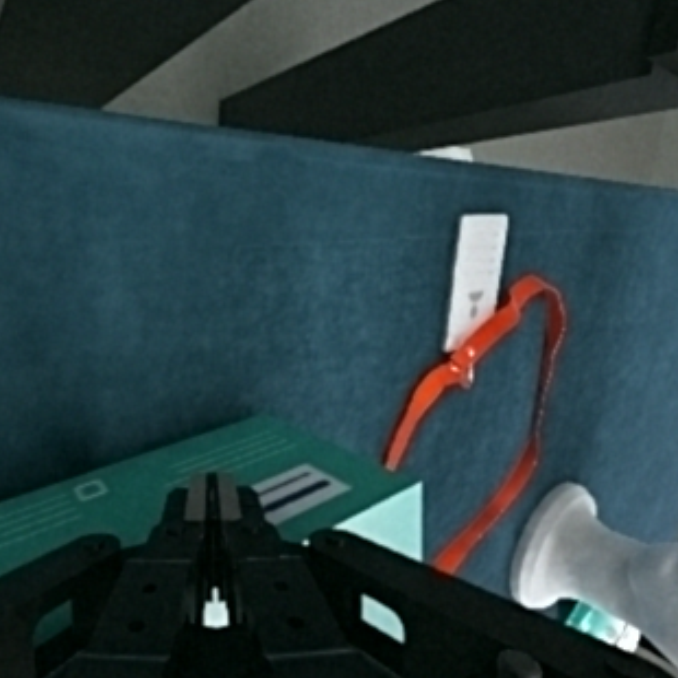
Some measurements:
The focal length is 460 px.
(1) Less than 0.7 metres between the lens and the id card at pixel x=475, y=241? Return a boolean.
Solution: true
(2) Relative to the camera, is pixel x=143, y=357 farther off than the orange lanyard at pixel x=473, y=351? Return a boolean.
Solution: false
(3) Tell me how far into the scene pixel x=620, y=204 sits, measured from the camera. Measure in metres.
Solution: around 0.533 metres
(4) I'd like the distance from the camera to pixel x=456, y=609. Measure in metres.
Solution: around 0.085 metres
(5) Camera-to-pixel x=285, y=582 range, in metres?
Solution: around 0.077 metres
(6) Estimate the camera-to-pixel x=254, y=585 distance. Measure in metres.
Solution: around 0.075 metres
